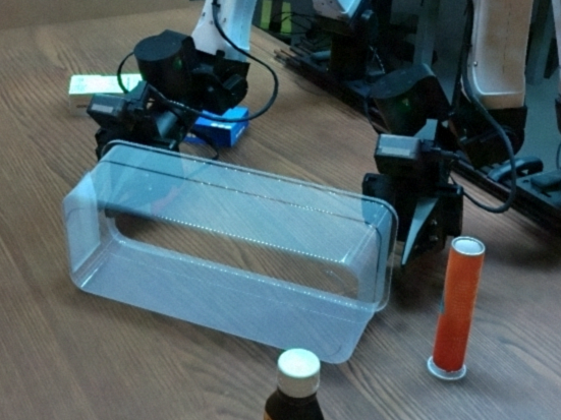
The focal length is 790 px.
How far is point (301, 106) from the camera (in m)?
1.274
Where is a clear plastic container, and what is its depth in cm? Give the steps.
Position in the image: (240, 257)
Endpoints: (61, 211), (389, 289)
Apparent span = √((389 − 61)² + (289 − 211)²) = 337 px
Physical span ≈ 32.3 cm
Distance from the camera = focal length × physical span / apparent span = 790 × 32.3 / 337 = 75.7 cm
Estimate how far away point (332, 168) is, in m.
1.081
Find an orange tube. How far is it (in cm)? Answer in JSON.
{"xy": [465, 258], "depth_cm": 65.8}
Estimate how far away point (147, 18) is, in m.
1.660
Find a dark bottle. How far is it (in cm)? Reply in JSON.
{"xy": [282, 414], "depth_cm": 56.6}
